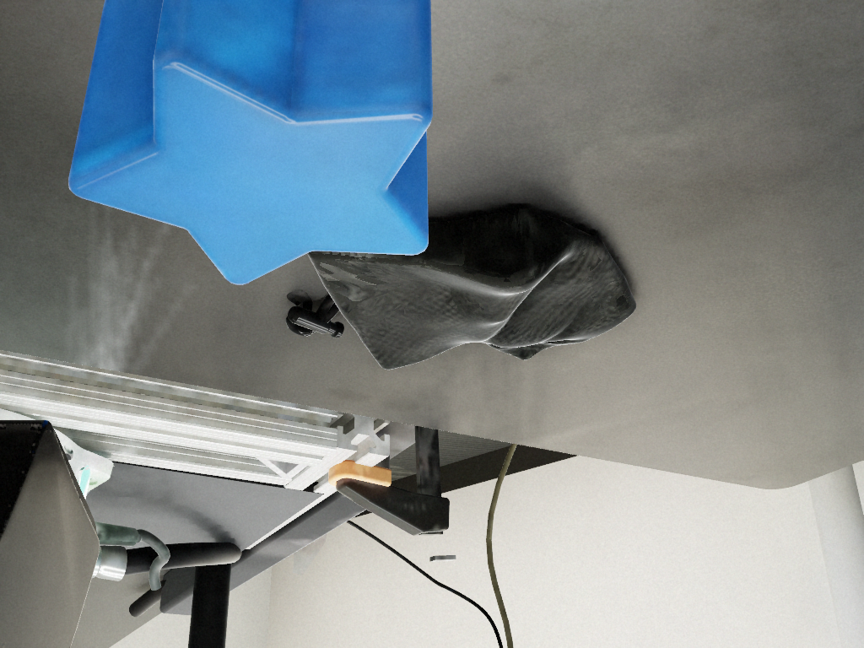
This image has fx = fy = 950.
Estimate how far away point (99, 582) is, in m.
1.120
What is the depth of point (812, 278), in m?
0.427
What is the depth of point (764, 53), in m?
0.302
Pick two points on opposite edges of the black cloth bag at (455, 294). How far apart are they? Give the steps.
True span ≈ 15.1 cm
Opposite edges: (286, 321), (619, 269)
Apparent span = sqrt((619 - 286)^2 + (321 - 269)^2) = 337 px
